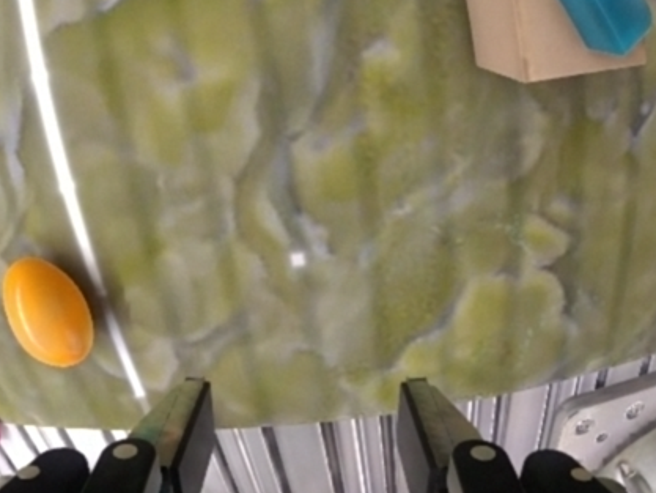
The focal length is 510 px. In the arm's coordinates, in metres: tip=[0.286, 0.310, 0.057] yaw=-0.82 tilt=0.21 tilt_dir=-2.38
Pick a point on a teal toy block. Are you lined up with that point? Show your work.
Teal toy block: at (625, 16)
Spot straight below the gripper: (307, 196)
Offset right in the picture: about 0.108 m
Offset up in the picture: about 0.098 m
Picture right, in the arm's axes = (cos(yaw), sin(yaw)) = (cos(-0.82), sin(-0.82)) = (0.682, -0.731)
Picture up, in the arm's axes = (-sin(yaw), cos(yaw)) = (0.731, 0.682)
Move = offset right * picture right + offset up * picture up = 0.108 * (0.682, -0.731) + 0.098 * (0.731, 0.682) = (0.145, -0.012) m
Goal = tip + move = (0.286, 0.310) + (0.145, -0.012) = (0.431, 0.298) m
Length of the move = sqrt(0.145^2 + (-0.012)^2) = 0.145 m
Lined up (within 0.02 m)? 0.145 >= 0.02, so no
